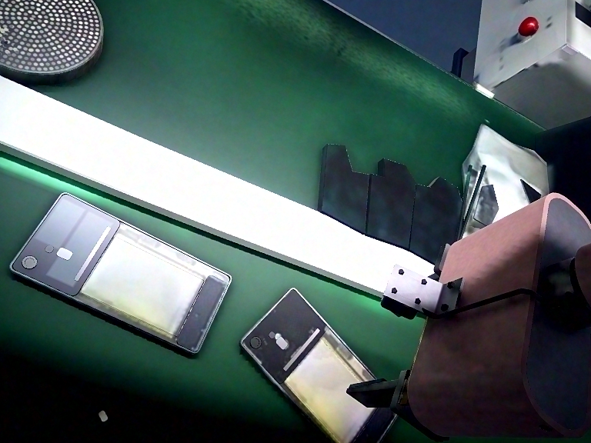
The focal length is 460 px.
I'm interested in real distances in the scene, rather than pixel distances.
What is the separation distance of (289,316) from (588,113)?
0.537m

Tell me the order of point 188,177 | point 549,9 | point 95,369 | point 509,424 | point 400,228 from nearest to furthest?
point 509,424
point 95,369
point 188,177
point 400,228
point 549,9

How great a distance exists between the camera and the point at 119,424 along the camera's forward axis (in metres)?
0.358

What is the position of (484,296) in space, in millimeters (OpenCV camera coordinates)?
(109, 43, 265)

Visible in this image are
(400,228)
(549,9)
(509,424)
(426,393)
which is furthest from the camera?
(549,9)

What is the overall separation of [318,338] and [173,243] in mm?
163

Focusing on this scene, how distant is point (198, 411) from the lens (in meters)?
0.384

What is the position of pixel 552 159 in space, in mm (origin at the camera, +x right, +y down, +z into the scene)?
(355, -86, 633)

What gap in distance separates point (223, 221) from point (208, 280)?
0.185 ft

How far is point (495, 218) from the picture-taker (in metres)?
0.563

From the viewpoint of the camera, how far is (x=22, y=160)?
15.35 inches

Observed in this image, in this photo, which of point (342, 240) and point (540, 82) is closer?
point (342, 240)

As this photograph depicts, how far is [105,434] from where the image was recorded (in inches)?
13.89

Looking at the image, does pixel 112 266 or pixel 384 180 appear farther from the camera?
pixel 384 180

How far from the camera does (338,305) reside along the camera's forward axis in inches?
18.41

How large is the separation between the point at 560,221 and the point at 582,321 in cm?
7.0

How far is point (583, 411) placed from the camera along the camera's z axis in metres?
0.218

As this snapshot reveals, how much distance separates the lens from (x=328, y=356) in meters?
0.437

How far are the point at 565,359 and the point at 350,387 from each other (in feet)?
0.547

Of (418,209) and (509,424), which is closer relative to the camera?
(509,424)

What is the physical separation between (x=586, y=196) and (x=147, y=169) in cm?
52.1

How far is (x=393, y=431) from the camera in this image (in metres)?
0.449

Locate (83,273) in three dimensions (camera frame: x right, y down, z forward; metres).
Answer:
(-0.173, 0.042, 0.374)
